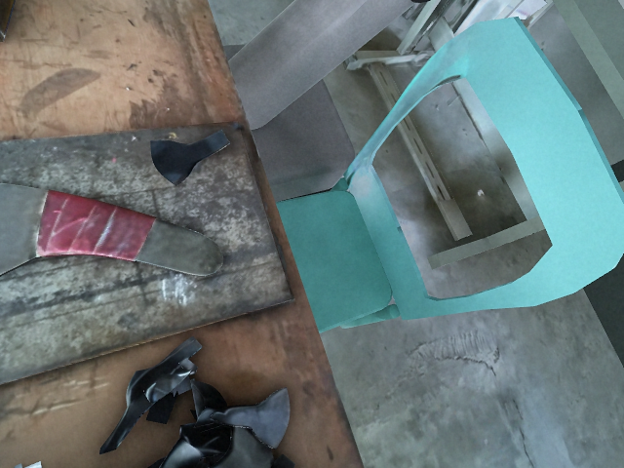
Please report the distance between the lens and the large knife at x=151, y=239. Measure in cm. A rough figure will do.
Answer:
The depth is 35 cm.
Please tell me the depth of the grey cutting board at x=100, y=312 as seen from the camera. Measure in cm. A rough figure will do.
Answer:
The camera is 32 cm from the grey cutting board at x=100, y=312.
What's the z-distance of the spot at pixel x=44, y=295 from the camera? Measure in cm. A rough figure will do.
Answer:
It's roughly 31 cm from the lens.
